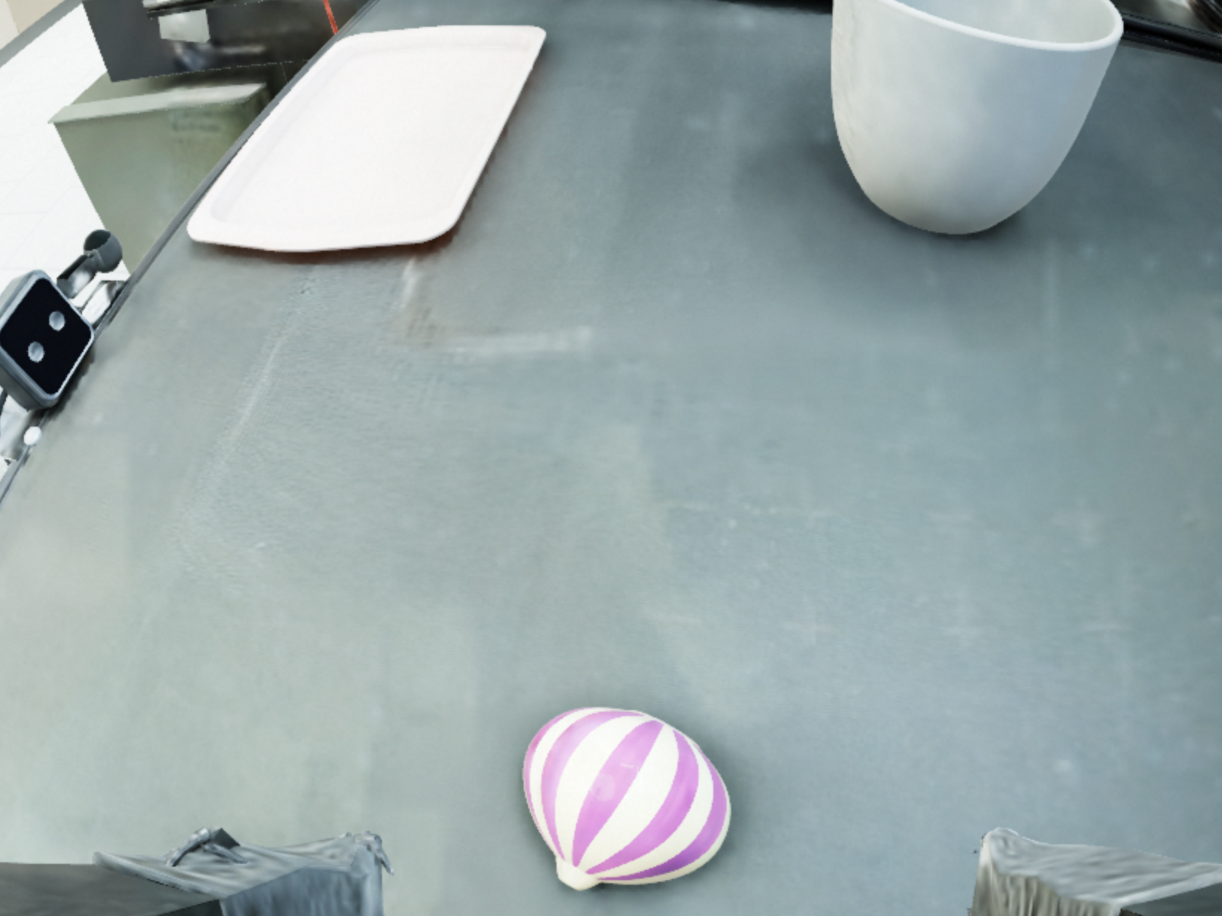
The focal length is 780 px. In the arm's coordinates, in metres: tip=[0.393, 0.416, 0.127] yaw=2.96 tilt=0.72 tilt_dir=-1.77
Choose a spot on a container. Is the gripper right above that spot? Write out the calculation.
Container: pixel (973, 55)
Where the gripper would land: (678, 908)
Gap right in the picture ≈ 0.100 m
Gap up in the picture ≈ 0.241 m
Picture right, in the arm's axes = (cos(yaw), sin(yaw)) = (cos(2.96), sin(2.96)) = (-0.984, 0.181)
Picture up, in the arm's axes = (-sin(yaw), cos(yaw)) = (-0.181, -0.984)
Move = gap right × picture right + gap up × picture up = 0.100 × (-0.984, 0.181) + 0.241 × (-0.181, -0.984) = (-0.142, -0.219) m
Goal = tip + move = (0.393, 0.416) + (-0.142, -0.219) = (0.251, 0.197) m
Distance to move = √((-0.142)² + (-0.219)²) = 0.261 m
Lined up (within 0.02 m)? 0.261 ≥ 0.02, so no
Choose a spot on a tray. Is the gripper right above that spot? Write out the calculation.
Tray: pixel (379, 120)
Where the gripper would land: (678, 908)
Gap right in the picture ≈ -0.175 m
Gap up in the picture ≈ 0.359 m
Picture right, in the arm's axes = (cos(yaw), sin(yaw)) = (cos(2.96), sin(2.96)) = (-0.984, 0.181)
Picture up, in the arm's axes = (-sin(yaw), cos(yaw)) = (-0.181, -0.984)
Move = gap right × picture right + gap up × picture up = -0.175 × (-0.984, 0.181) + 0.359 × (-0.181, -0.984) = (0.107, -0.385) m
Goal = tip + move = (0.393, 0.416) + (0.107, -0.385) = (0.500, 0.031) m
Distance to move = √(0.107² + (-0.385)²) = 0.400 m
Lined up (within 0.02 m)? 0.400 ≥ 0.02, so no
